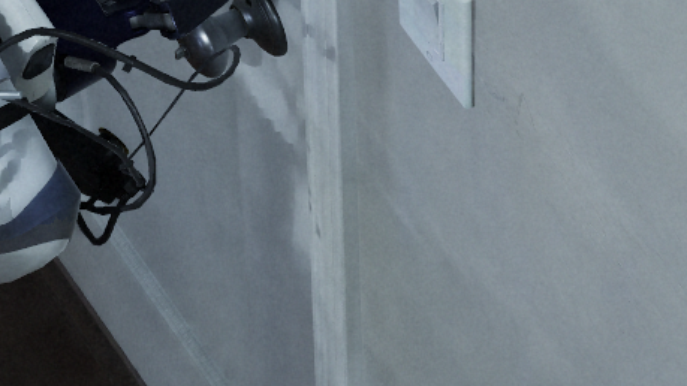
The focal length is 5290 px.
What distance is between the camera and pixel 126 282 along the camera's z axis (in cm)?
442.8

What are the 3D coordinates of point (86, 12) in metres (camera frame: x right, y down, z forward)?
(-0.169, -0.118, 3.468)

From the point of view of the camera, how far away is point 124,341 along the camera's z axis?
14.890 ft

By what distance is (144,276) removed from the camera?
4.384 meters

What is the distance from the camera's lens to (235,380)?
14.033 ft

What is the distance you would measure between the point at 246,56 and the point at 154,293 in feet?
2.096

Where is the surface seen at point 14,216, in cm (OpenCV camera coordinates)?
(-20.6, 1.5, 330.8)

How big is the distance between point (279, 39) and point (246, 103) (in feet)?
0.594

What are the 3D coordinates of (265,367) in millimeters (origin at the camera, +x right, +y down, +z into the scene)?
(-61, 137, 4148)

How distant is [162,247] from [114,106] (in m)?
0.143

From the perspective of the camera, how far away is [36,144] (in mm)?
3342

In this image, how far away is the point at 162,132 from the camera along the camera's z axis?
4.089m

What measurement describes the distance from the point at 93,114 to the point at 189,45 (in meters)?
0.613

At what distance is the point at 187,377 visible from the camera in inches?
173.08

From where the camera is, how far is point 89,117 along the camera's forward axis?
4.276m

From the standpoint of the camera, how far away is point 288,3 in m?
3.614
